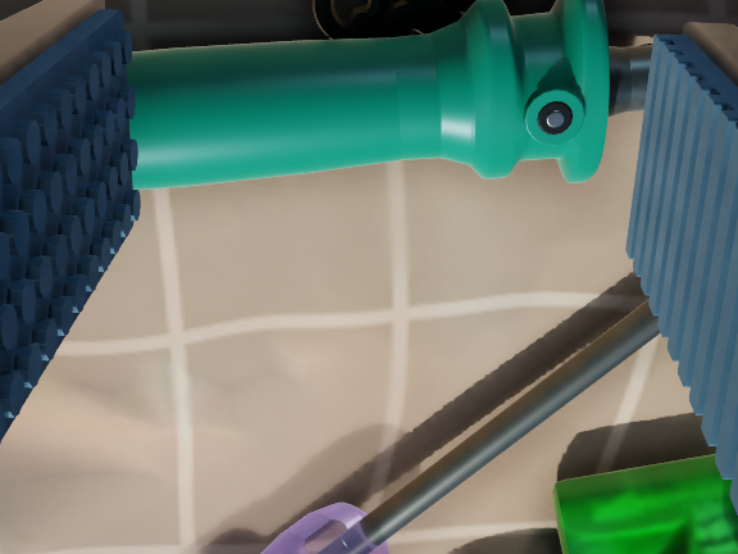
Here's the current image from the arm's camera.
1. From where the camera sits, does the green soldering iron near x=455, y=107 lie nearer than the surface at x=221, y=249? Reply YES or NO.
YES
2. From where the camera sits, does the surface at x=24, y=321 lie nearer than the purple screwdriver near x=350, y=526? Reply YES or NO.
YES
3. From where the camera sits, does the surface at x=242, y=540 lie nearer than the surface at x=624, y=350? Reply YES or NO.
NO
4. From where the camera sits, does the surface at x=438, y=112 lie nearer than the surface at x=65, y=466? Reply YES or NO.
YES
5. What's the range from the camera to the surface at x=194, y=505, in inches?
8.7 in
